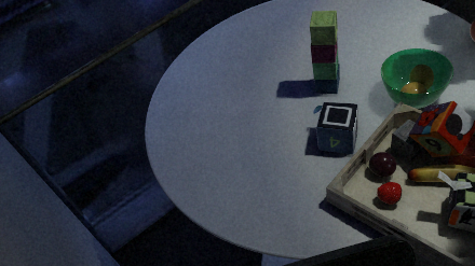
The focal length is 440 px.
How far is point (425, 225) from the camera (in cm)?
85.6
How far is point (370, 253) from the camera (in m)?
0.416
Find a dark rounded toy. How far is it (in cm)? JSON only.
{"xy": [379, 164], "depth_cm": 91.1}
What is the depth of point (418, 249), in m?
0.821
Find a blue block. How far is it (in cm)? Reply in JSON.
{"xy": [331, 86], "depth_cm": 110.9}
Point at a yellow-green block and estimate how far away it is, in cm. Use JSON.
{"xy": [328, 27], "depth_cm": 96.6}
